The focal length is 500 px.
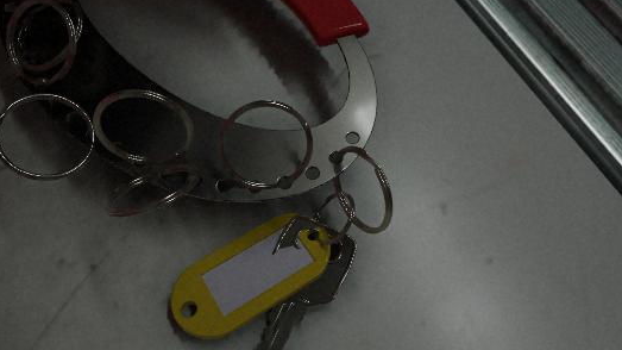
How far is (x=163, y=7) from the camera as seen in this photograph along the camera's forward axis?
18.7cm

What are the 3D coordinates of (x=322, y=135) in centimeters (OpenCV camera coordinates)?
(0.3, -1.1, 14.0)

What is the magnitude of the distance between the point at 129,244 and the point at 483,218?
108mm

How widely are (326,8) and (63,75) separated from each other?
0.080m

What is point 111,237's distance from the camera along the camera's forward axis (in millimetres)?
147

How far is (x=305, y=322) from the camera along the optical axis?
0.456 feet

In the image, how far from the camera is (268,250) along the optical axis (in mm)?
144

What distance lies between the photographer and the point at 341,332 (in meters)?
0.138

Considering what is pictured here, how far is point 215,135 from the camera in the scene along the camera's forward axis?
139 mm

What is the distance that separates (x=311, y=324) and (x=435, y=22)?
0.398 feet

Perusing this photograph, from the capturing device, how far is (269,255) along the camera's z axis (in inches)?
5.62

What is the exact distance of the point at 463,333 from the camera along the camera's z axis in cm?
13.9

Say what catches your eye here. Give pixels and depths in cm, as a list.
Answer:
- key [275,257]: 14.2 cm

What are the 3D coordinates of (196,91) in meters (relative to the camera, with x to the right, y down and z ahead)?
(-0.039, -0.029, 0.171)

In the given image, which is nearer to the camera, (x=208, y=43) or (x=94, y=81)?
(x=94, y=81)

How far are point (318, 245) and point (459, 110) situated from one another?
72 millimetres

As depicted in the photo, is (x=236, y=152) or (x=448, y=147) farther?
(x=448, y=147)

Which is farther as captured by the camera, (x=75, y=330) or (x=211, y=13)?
(x=211, y=13)
